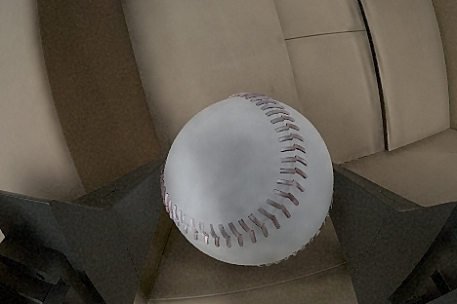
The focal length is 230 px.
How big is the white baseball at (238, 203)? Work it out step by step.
Real size ≈ 5.9 cm
Endpoints: (212, 257), (288, 105)
Size in the image = √((288 − 212)² + (257 − 105)²) = 170 px
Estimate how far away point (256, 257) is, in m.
0.075
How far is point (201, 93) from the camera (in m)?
0.152
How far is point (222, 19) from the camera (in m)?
0.137
